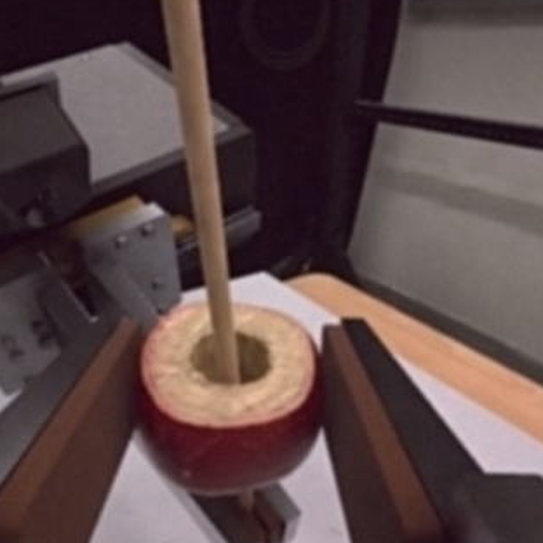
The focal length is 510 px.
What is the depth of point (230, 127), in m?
0.16
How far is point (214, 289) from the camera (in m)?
0.06
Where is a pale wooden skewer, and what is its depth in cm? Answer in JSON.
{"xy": [188, 75], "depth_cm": 4.0}
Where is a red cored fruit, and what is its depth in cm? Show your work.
Location: (211, 456)
Opposite edges: (134, 398), (325, 398)
Span in the image = 325 - 134 = 191 px
Actual span ≈ 2.7 cm
Distance = focal length * actual span / span in the image = 510 * 2.7 / 191 = 7.2 cm
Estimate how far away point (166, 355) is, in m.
0.07
